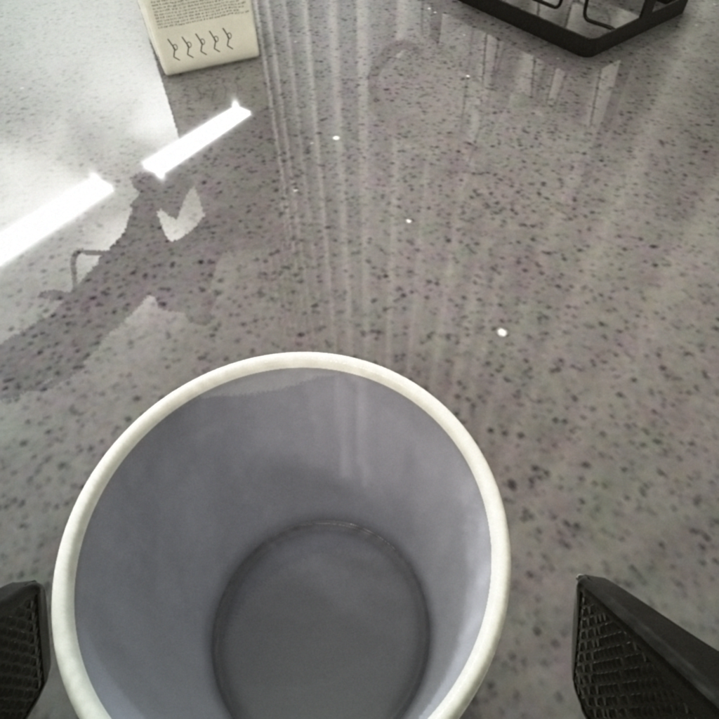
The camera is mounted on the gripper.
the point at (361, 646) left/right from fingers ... 0.01m right
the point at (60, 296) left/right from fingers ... 0.14m left
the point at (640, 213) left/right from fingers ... 0.16m right
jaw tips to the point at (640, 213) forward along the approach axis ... 0.21m
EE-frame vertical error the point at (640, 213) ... 0.09m up
